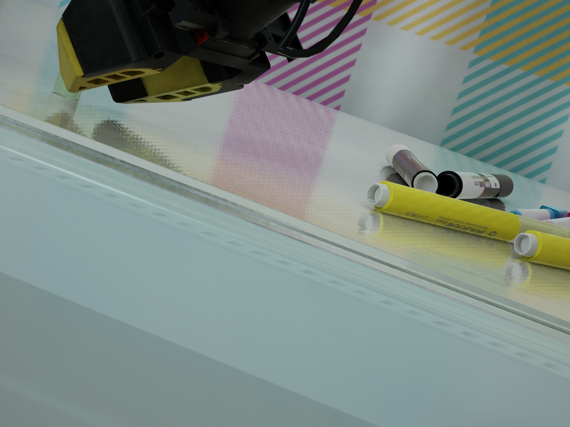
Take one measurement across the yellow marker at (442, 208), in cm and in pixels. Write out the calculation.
Real size ≈ 1.5 cm
Edges: (439, 225), (446, 196)
Apparent size = sqrt((446 - 439)^2 + (225 - 196)^2) = 30 px
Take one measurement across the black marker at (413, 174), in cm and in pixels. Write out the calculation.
Real size ≈ 1.5 cm
Edges: (406, 182), (424, 164)
Apparent size = sqrt((424 - 406)^2 + (182 - 164)^2) = 25 px
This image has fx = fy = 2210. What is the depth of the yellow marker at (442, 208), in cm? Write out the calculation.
Depth = focal length * real size / apparent size = 2210 * 1.5 / 30 = 110.5 cm
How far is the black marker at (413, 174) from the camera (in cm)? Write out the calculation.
Depth = focal length * real size / apparent size = 2210 * 1.5 / 25 = 132.6 cm
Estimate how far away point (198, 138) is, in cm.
117.7
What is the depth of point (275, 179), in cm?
110.1
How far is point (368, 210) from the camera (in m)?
1.099
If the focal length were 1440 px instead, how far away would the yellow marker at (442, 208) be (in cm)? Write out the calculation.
Depth = focal length * real size / apparent size = 1440 * 1.5 / 30 = 72.0 cm
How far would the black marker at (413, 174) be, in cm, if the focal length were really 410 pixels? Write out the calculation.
Depth = focal length * real size / apparent size = 410 * 1.5 / 25 = 24.6 cm
